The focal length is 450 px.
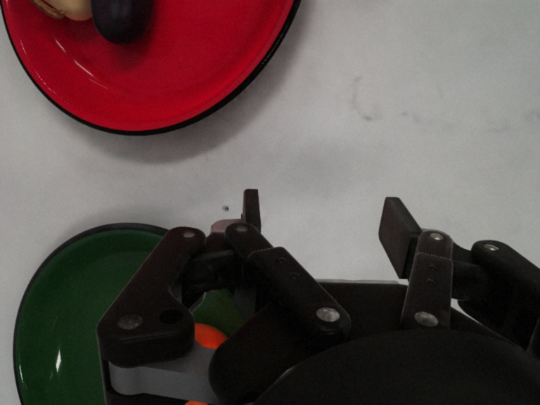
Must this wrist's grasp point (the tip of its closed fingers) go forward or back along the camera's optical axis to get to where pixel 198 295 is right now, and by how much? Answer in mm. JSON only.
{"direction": "back", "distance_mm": 53}

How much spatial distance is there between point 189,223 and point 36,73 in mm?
160

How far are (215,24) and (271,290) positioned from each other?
0.815 ft

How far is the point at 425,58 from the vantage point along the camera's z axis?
0.285 m

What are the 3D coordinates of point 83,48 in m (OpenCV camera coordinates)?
(-0.148, -0.122, 0.357)

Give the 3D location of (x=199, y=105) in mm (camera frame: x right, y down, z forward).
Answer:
(-47, -65, 299)

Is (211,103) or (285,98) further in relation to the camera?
(285,98)

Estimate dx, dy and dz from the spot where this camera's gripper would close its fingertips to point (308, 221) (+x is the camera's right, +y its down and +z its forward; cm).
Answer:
(0.4, 1.0, 10.2)

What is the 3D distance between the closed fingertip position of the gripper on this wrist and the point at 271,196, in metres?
0.111

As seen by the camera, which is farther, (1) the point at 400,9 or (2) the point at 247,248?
(1) the point at 400,9

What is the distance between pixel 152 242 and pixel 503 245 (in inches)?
9.40

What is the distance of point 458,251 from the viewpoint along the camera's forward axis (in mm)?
168

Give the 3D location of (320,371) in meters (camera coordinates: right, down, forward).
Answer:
(0.009, 0.030, 0.078)

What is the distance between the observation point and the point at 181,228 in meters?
0.157

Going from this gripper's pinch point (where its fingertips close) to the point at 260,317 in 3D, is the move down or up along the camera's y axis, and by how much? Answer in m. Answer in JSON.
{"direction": "down", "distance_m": 0.029}

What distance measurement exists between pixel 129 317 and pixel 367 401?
2.63 inches

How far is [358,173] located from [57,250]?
0.232 meters

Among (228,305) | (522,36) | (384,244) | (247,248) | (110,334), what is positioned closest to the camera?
(110,334)

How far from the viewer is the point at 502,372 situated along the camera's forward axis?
0.073m

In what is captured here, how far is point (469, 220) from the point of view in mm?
283

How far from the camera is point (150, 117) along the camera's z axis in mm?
316

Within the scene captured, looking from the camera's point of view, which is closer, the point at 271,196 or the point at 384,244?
the point at 384,244

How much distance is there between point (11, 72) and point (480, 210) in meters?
0.387

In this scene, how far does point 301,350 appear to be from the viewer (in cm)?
11.1

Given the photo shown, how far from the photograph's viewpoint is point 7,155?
0.393 m

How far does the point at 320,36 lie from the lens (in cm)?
30.4

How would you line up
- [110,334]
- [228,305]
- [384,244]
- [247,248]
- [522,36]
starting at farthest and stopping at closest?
[228,305]
[522,36]
[384,244]
[247,248]
[110,334]
